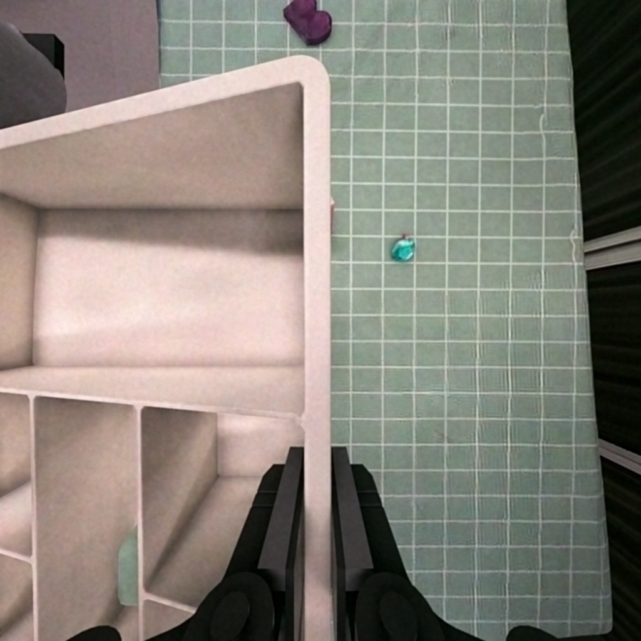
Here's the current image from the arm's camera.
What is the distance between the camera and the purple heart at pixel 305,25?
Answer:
11.2 inches
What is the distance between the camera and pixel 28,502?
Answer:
3.5 inches
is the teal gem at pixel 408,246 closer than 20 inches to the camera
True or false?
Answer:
True
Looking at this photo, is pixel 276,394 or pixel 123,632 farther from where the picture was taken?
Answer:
Pixel 123,632
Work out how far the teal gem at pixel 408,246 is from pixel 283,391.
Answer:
11.0 inches
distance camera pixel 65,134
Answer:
2.4 inches
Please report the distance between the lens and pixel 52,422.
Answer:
2.9 inches
